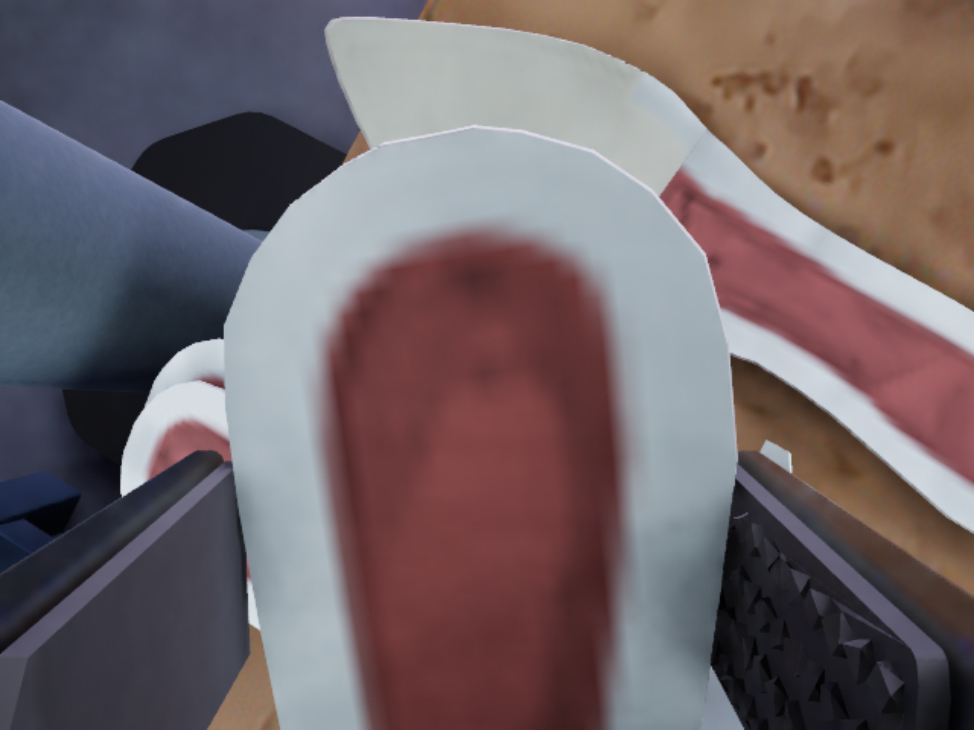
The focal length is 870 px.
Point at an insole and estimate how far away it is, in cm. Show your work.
Pixel: (471, 314)
Edges: (228, 427), (735, 427)
Size in the image = 735 - 228 = 507 px
Actual size ≈ 5.5 cm
Depth = focal length × actual size / size in the image = 870 × 5.5 / 507 = 9.4 cm
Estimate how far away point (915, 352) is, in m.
0.255
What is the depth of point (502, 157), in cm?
8.9
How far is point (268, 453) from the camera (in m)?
0.097
